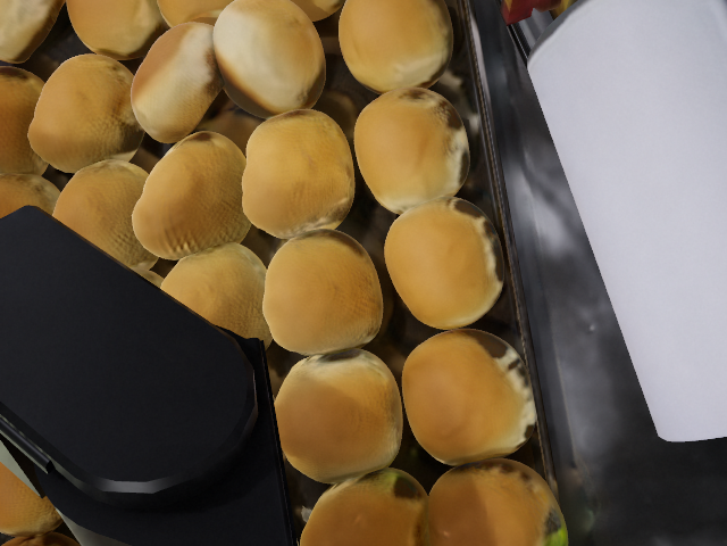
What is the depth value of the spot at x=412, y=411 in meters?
Approximately 0.426 m

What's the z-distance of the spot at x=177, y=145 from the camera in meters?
Approximately 0.485 m

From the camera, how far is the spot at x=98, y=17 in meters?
Approximately 0.504 m

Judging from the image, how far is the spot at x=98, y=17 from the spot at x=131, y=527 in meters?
Approximately 0.391 m

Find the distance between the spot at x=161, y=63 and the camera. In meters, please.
Approximately 0.457 m

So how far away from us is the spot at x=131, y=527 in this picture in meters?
Approximately 0.253 m

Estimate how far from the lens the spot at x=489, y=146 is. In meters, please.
Approximately 0.481 m

